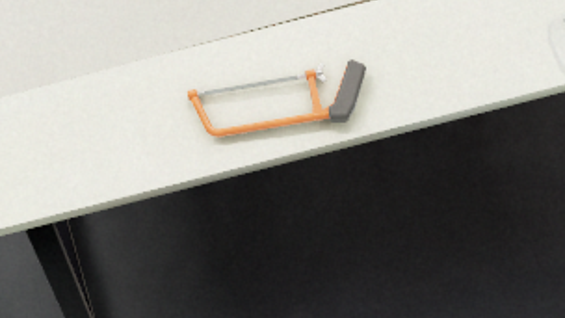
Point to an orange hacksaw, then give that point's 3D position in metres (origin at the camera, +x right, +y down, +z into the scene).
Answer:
(341,112), at (0.080, -0.064, 2.339)

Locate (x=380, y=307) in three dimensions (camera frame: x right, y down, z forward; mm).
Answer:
(175, 266, 3035)

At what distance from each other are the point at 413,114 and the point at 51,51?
522 millimetres

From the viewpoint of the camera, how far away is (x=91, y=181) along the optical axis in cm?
233.2

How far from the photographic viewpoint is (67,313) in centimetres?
274.1

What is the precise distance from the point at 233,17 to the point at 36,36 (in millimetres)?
283

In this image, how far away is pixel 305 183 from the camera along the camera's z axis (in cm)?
313.8

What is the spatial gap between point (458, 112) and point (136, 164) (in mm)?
451

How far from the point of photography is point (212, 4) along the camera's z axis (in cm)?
243.9

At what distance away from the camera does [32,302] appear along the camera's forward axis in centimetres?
305.6

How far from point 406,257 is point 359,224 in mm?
106

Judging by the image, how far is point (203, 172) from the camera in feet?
7.654

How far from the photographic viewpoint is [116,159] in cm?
234.4

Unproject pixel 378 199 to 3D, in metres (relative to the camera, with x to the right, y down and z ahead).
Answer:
(0.176, 0.075, 3.121)

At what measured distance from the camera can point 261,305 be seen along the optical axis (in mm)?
3042
